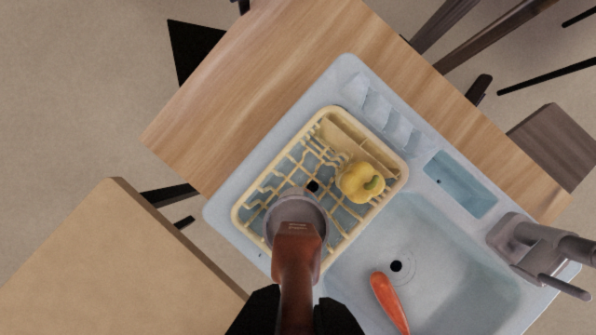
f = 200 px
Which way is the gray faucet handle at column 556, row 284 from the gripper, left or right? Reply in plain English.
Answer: Compared with the jaws, the gray faucet handle at column 556, row 284 is off to the right.
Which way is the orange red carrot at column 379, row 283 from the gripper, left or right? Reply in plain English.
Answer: Compared with the jaws, the orange red carrot at column 379, row 283 is off to the right.
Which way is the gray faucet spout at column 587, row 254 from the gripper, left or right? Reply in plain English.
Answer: Compared with the jaws, the gray faucet spout at column 587, row 254 is off to the right.
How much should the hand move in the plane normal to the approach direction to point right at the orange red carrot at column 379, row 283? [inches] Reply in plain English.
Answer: To center the orange red carrot at column 379, row 283 on the tool axis, the gripper moves 4.3 in right and 3.9 in down.
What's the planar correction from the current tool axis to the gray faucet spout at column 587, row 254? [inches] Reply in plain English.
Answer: Aligning the claw with the gray faucet spout at column 587, row 254 in gripper coordinates takes 9.7 in right and 0.4 in down.
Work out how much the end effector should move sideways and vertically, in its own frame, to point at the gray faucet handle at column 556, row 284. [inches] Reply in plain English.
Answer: The alignment correction needed for the gray faucet handle at column 556, row 284 in the end effector's frame is 8.8 in right and 1.5 in down.
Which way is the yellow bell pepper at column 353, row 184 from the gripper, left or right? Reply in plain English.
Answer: Compared with the jaws, the yellow bell pepper at column 353, row 184 is off to the right.
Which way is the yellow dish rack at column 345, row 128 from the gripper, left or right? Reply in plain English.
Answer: Compared with the jaws, the yellow dish rack at column 345, row 128 is off to the right.
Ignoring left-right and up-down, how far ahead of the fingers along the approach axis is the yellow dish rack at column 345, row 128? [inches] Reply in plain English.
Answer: The approach depth from the fingertips to the yellow dish rack at column 345, row 128 is about 6.6 in.
